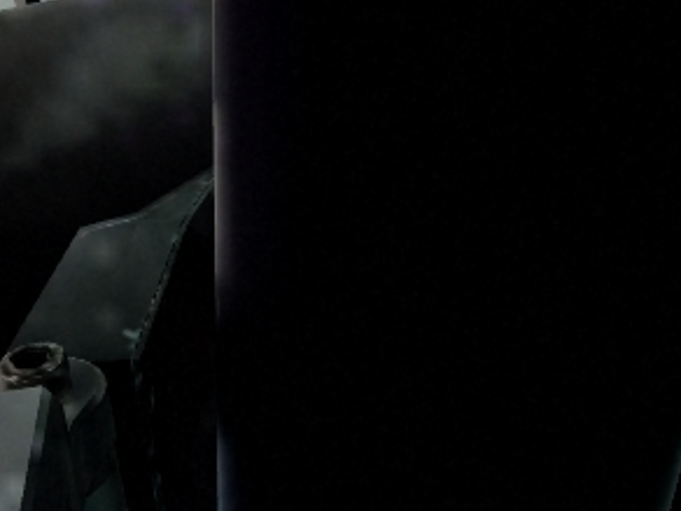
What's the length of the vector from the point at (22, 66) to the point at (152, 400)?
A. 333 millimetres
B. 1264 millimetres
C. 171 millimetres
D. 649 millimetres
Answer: A.
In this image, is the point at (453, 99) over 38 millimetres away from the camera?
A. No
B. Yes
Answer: B.
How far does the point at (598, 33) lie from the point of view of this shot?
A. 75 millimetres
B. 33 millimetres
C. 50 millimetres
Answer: A.
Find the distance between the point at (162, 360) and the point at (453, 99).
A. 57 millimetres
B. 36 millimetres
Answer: B.
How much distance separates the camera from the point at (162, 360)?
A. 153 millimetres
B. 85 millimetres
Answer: B.
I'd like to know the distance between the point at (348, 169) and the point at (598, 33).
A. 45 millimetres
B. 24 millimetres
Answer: B.
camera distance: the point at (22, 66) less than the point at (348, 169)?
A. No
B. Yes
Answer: A.
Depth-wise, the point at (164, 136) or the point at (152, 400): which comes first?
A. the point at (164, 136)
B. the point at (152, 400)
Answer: B.
